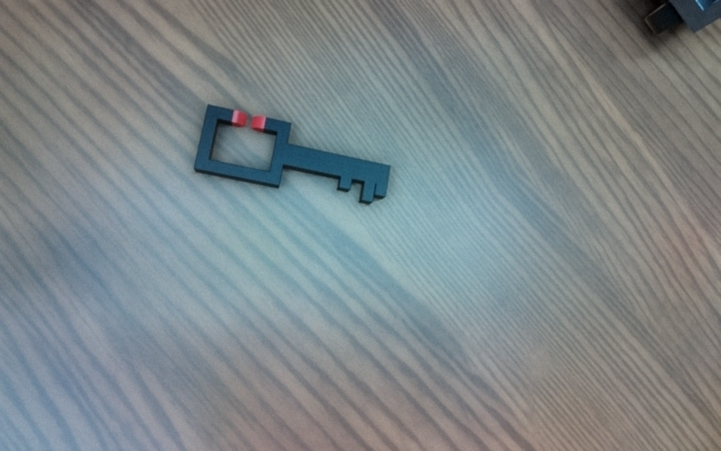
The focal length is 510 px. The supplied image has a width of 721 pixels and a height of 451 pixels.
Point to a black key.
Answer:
(348, 168)

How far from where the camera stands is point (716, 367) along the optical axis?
0.937ft

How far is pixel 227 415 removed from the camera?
23.2cm

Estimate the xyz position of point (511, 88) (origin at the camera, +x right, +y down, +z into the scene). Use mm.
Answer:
(84, -76, 282)

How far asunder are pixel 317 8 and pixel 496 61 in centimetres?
10.2

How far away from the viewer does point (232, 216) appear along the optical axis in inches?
9.58

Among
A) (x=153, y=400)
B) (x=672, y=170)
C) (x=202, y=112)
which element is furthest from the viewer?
(x=672, y=170)

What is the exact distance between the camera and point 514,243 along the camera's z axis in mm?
271

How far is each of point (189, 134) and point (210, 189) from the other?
2.8 cm

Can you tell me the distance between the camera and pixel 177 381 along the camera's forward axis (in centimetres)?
22.9

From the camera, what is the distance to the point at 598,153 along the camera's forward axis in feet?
0.945

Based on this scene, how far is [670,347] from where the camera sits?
281 mm

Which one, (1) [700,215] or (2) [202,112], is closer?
(2) [202,112]

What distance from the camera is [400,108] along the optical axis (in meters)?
0.268

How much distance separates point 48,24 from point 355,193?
0.164 metres

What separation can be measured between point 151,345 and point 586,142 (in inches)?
9.87

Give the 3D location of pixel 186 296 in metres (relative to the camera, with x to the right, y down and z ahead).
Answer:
(-0.080, 0.033, 0.235)

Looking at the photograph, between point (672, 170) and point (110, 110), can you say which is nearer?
point (110, 110)
